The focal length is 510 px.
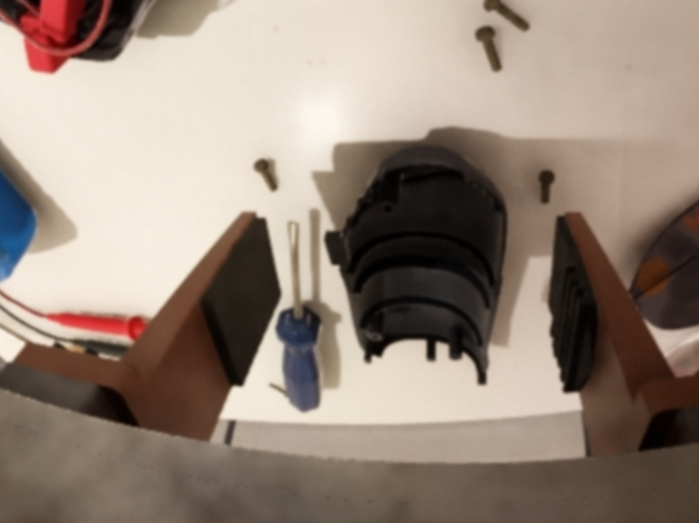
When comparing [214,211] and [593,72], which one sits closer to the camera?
[593,72]

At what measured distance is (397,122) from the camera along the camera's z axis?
0.13 m

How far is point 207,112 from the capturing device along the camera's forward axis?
13.7cm

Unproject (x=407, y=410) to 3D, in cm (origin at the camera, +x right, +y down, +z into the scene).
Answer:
(3.0, 8.4, 27.9)

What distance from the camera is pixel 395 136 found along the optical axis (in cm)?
13.3

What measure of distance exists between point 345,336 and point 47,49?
16.2cm

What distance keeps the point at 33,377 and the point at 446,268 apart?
4.92 inches

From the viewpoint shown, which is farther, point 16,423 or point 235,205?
point 235,205

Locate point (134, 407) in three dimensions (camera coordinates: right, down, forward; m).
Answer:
(-0.036, 0.024, 0.078)

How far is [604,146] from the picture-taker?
0.12 metres

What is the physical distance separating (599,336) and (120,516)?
8.2cm

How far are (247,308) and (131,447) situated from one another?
0.196 ft

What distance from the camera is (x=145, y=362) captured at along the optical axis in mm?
87

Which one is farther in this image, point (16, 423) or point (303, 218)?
point (303, 218)

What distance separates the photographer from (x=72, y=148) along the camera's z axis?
0.16 m

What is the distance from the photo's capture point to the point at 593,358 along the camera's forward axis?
0.09 metres

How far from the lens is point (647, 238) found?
14.9 centimetres
